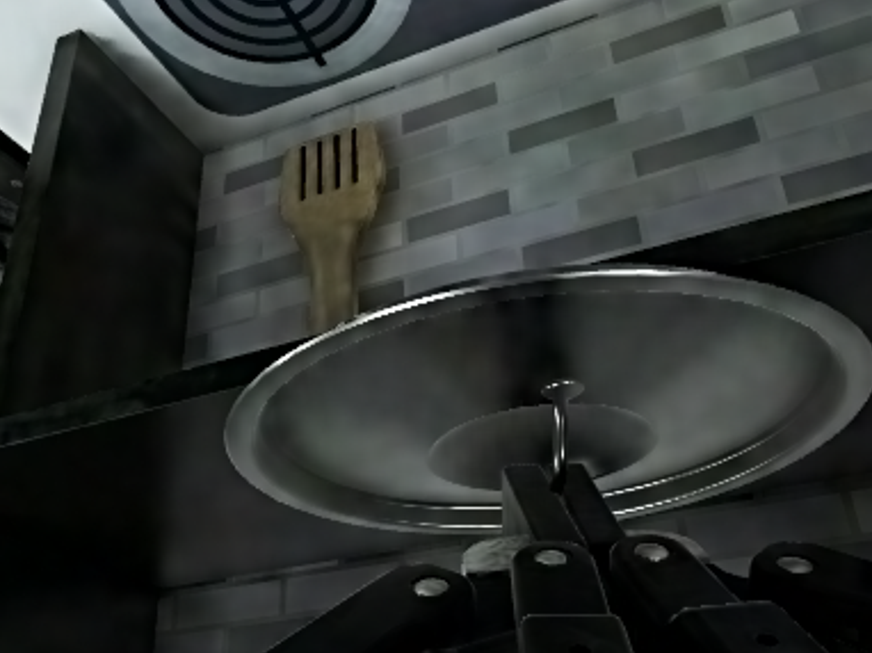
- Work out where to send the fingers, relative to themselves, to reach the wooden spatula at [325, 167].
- Roughly 5.2 cm to the left, 5.9 cm up and 21.8 cm forward.
